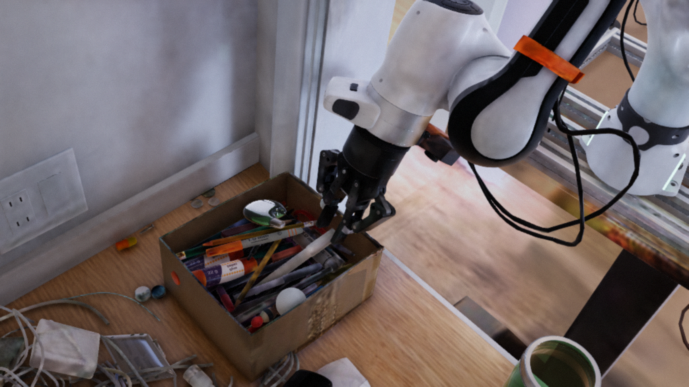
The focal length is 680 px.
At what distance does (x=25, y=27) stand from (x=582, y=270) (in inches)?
68.22

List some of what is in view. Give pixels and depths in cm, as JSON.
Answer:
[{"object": "marker", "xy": [292, 232], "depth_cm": 95.4}, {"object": "grey pen", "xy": [304, 272], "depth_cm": 92.5}]

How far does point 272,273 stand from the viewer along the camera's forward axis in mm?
930

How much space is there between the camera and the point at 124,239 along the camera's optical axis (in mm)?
1006

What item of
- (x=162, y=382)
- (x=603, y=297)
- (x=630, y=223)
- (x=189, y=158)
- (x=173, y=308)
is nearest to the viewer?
(x=162, y=382)

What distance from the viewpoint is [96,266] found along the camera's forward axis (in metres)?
0.98

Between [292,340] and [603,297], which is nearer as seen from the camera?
[292,340]

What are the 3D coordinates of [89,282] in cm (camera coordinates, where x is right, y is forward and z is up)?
(-35.9, 96.2, -12.6)

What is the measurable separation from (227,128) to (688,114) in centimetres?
71.7

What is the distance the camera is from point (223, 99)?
40.02 inches

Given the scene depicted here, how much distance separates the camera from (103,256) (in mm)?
994

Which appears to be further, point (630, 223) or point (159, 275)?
point (630, 223)

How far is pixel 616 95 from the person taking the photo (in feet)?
4.70

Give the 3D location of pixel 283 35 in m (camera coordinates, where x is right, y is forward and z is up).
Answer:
(-0.082, 0.915, 0.213)

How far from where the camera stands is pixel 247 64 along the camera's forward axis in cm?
100.9

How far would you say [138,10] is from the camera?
80.7 cm

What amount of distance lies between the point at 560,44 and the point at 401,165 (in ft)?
5.17

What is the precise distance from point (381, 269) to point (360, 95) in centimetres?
32.6
